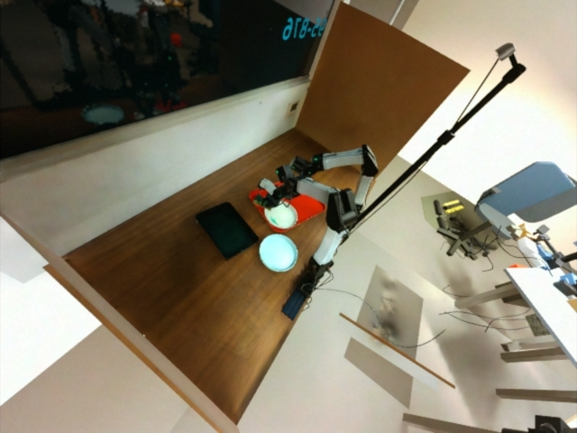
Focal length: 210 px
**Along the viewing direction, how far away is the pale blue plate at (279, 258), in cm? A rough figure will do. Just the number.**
101

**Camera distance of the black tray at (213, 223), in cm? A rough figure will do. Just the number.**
100

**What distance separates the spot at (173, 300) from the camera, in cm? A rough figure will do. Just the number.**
78

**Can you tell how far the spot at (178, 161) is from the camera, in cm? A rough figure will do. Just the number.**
93

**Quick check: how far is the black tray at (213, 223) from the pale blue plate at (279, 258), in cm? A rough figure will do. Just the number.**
36

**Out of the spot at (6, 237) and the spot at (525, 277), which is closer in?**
spot at (6, 237)

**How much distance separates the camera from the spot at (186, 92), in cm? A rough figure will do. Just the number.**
79

